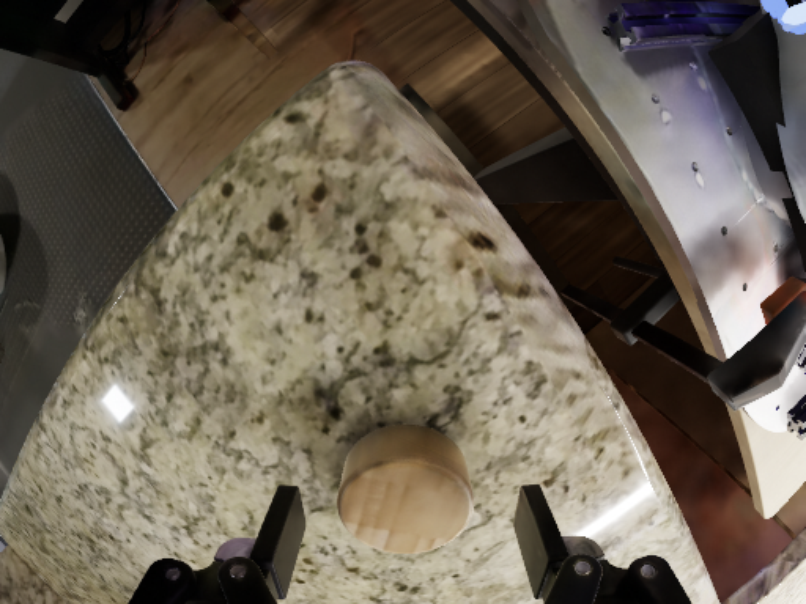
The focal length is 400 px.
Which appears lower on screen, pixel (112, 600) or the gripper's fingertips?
pixel (112, 600)
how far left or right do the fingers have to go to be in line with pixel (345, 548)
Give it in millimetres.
left: 29 millimetres
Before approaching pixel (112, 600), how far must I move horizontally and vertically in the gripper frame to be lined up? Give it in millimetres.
left: 230 millimetres, down: 170 millimetres
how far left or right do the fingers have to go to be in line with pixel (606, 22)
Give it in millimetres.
right: 97 millimetres
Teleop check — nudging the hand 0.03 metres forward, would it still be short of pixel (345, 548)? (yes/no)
no
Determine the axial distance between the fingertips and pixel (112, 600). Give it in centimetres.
1.1 centimetres
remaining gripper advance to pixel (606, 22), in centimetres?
5.0 centimetres
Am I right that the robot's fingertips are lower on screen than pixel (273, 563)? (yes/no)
no
